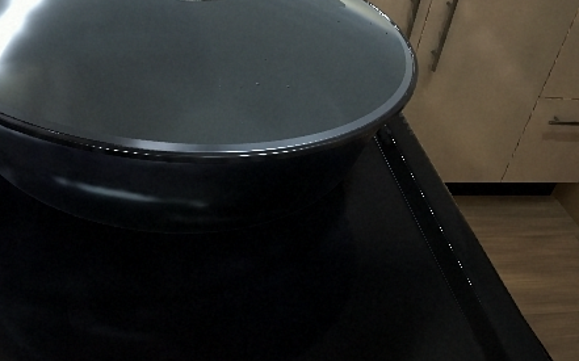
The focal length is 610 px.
### Can you measure the point at (107, 155) to the point at (307, 236)?
(A) 13.0 centimetres (B) 28.3 centimetres
(A) 13.0 centimetres

### Now find how far the point at (445, 243) is from the point at (131, 309).
(A) 35.0 centimetres (B) 16.8 centimetres
(B) 16.8 centimetres

### Depth of the point at (131, 309) from the viewer?
(A) 59.2 centimetres (B) 27.7 centimetres (C) 126.4 centimetres (D) 13.0 centimetres
(B) 27.7 centimetres

### nearer the camera? the point at (107, 155) or the point at (164, 278)
(A) the point at (164, 278) (B) the point at (107, 155)
(B) the point at (107, 155)

### Let me check the distance from the point at (156, 166) to the point at (411, 299).
(A) 54.5 centimetres (B) 22.7 centimetres (C) 35.2 centimetres (D) 14.7 centimetres
(D) 14.7 centimetres

### Is the point at (156, 166) further away from the camera than the point at (445, 243)?
(A) Yes (B) No
(B) No

### Where along the depth axis is the point at (307, 236), counting from the camera?
(A) 33.4 centimetres (B) 53.4 centimetres (C) 20.9 centimetres (D) 13.0 centimetres
(A) 33.4 centimetres

### How far is the point at (411, 299) from where the picture was taken?
(A) 45.0 centimetres (B) 96.8 centimetres (C) 66.0 centimetres (D) 30.7 centimetres
(D) 30.7 centimetres

